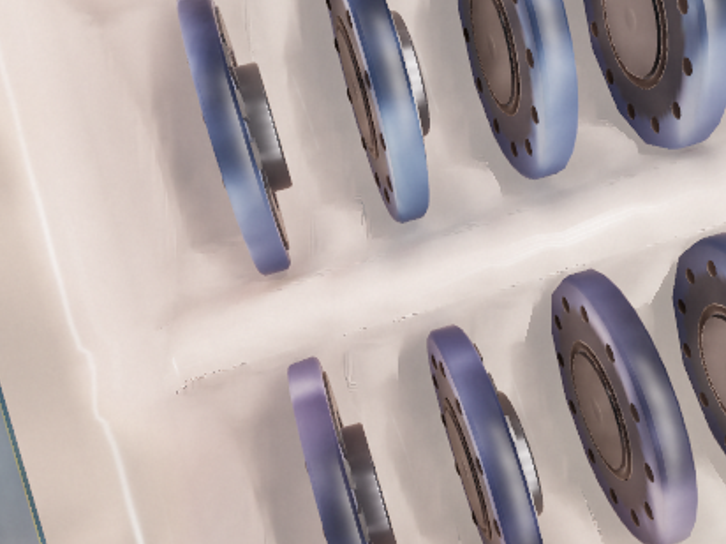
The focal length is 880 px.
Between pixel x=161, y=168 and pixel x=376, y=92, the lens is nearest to pixel x=376, y=92.
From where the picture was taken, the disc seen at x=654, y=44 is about 12.6 cm away.
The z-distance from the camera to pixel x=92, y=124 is 11.4 cm.
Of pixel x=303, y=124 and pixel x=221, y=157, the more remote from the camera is pixel x=303, y=124.
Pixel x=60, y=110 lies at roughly 10.8 cm from the camera.
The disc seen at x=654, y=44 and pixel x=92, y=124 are 7.9 cm apart.
